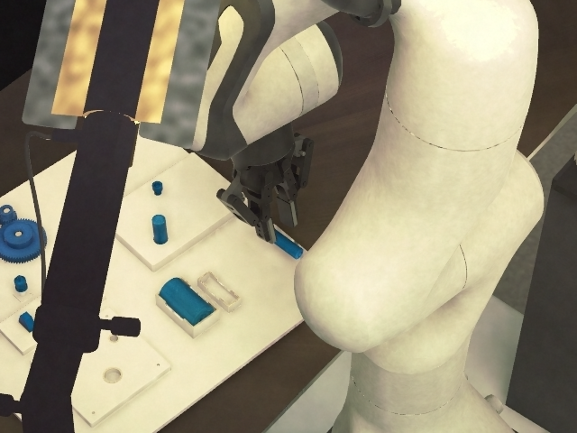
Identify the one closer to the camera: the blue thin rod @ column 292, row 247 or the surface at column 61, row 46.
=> The surface at column 61, row 46.
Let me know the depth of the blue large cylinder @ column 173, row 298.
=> 1.59 metres.
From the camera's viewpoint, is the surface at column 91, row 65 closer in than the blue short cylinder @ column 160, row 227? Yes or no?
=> Yes.
